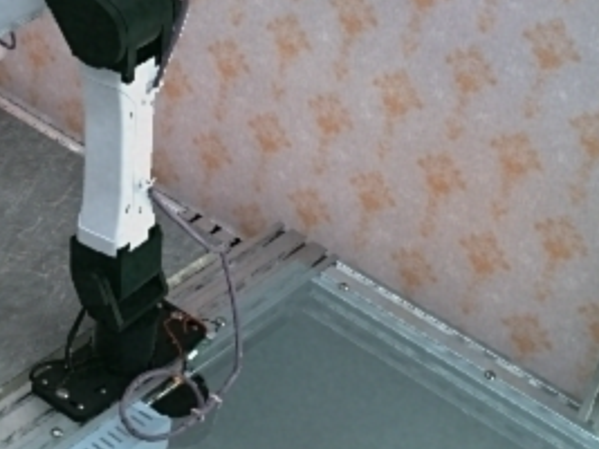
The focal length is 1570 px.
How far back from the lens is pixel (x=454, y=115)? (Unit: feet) Approximately 5.3 ft
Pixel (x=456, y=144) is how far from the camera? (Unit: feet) Approximately 5.3 ft
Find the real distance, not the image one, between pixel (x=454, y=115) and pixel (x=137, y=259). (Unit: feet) Approximately 1.2 ft
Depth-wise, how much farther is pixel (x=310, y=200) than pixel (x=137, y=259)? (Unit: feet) Approximately 1.0 ft
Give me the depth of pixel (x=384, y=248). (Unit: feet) Approximately 5.7 ft
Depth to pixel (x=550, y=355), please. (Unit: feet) Approximately 5.5 ft
